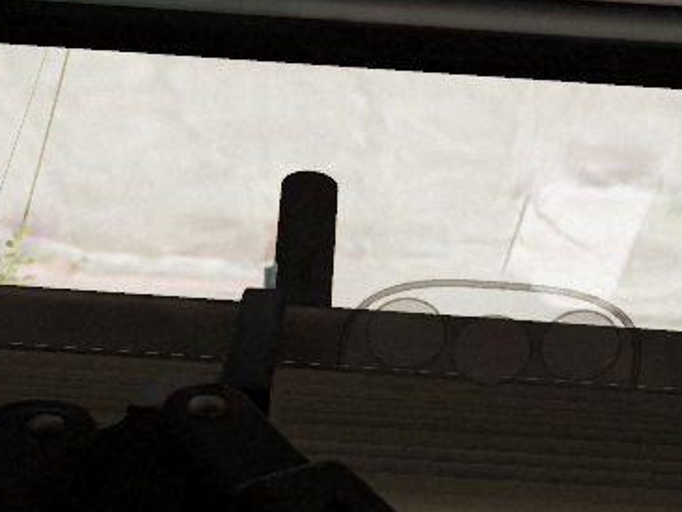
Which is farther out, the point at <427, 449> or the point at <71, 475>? the point at <427, 449>
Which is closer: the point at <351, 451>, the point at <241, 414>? the point at <241, 414>
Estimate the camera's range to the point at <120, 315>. 17.8 cm
